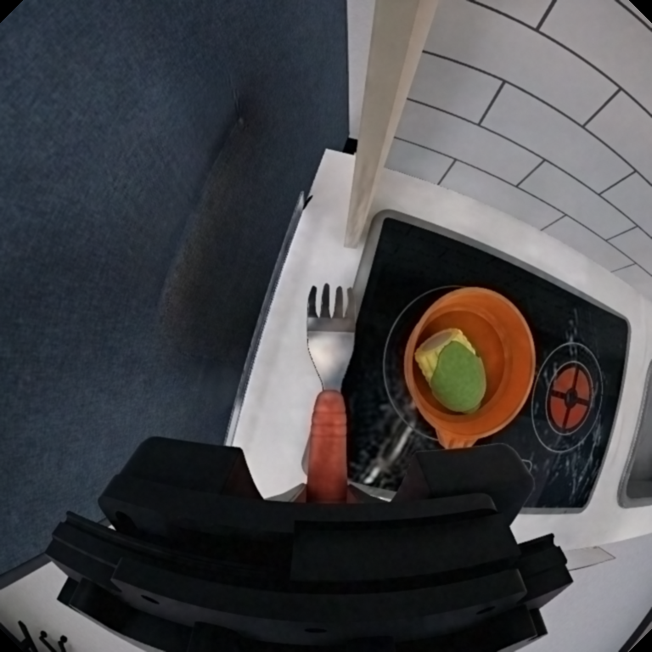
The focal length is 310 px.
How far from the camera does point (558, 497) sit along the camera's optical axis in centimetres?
17.8

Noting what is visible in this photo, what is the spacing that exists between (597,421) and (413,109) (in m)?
0.283

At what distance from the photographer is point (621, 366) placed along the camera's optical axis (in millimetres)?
189

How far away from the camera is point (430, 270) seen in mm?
196

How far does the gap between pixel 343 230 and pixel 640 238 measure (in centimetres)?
23.9

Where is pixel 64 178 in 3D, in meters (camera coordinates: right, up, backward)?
(-0.167, 0.094, -0.129)

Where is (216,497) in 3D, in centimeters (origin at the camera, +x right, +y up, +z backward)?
(-1.5, -2.3, -3.5)

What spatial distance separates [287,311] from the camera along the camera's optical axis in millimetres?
197

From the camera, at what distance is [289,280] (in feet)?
0.653

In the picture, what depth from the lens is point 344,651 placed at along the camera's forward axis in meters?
0.024

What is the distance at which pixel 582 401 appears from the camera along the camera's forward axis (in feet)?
0.611

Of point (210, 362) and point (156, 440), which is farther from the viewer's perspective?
point (210, 362)

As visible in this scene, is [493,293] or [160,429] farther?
[160,429]

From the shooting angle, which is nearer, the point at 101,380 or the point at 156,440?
the point at 156,440

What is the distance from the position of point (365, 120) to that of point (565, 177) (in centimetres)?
15.3

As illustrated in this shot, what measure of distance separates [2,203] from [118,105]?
0.352ft

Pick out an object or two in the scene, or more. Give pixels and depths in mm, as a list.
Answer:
- fork (323, 334): 149 mm

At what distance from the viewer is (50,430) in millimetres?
161
